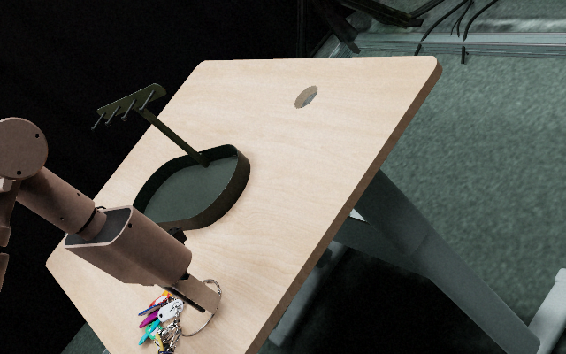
Q1. I'd like the distance from the camera to the dark key stand at column 188, row 178. (in m) Digits only.
A1. 1.129

Q2. Which sits further from the lens, pixel column 565, row 123 or the large silver key ring at column 155, row 334?
A2. pixel column 565, row 123

Q3. In the actual world, the large silver key ring at column 155, row 334 is how far from the dark key stand at column 188, row 178? (in m) Digits only.
A3. 0.339

Q4. If I drew a straight line from pixel column 290, row 166 to pixel column 200, row 114, how long would it be? (in m) Digits only.
A4. 0.428

Q5. How much distance lies between pixel column 565, row 123 and pixel column 542, row 62, point to point? (in m) Digits only.
A5. 0.260

Q6. Could you work out the distance between pixel column 530, row 35 and pixel column 217, row 280? (in m) Digits only.
A6. 1.255

Q7. Which one is farther, camera-wise: pixel column 200, row 114 or pixel column 530, row 35?
A7. pixel column 530, row 35

Q8. quick check: pixel column 542, row 62 or pixel column 290, row 166 closer to cam?
A8. pixel column 290, row 166

